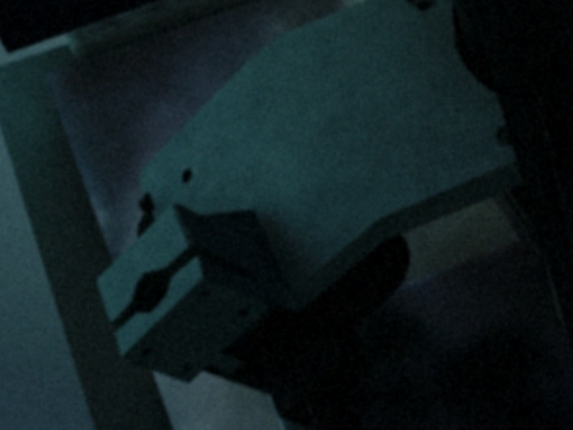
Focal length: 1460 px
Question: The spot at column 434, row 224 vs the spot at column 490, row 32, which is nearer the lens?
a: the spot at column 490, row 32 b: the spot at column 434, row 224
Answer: a

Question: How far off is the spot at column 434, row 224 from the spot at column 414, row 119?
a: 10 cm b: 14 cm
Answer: b

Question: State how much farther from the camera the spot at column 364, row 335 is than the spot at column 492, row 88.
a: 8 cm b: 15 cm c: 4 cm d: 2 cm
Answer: a

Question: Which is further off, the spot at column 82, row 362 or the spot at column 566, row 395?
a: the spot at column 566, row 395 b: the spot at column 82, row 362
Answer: b

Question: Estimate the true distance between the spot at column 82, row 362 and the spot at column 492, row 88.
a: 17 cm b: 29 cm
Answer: a

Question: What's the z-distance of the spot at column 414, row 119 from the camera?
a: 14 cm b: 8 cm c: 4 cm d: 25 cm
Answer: d

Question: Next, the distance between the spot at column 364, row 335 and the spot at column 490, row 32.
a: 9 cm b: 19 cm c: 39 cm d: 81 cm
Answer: b

